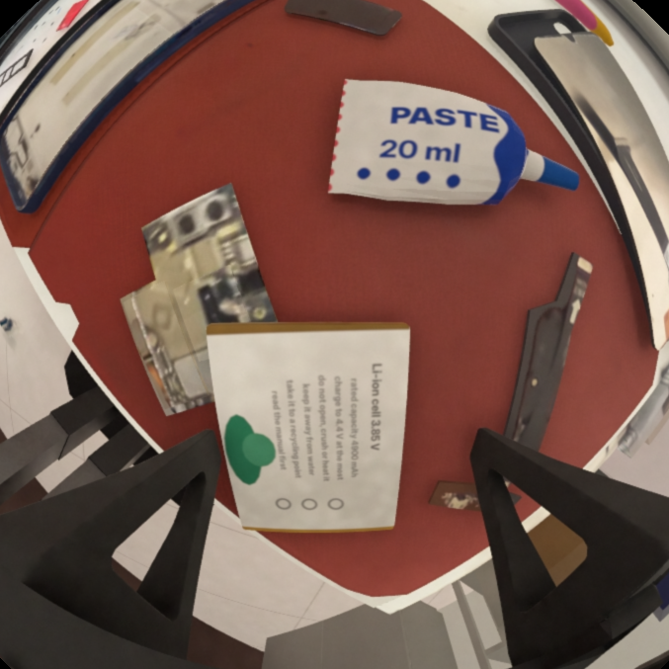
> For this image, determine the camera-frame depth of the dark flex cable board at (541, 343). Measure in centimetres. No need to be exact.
10
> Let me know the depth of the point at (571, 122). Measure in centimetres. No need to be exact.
8
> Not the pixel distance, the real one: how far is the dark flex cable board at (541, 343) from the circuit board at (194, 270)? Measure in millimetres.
124
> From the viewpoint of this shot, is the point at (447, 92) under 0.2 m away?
Yep.
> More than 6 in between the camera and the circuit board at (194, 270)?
Nope.
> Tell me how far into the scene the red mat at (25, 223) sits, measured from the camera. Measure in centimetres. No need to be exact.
9
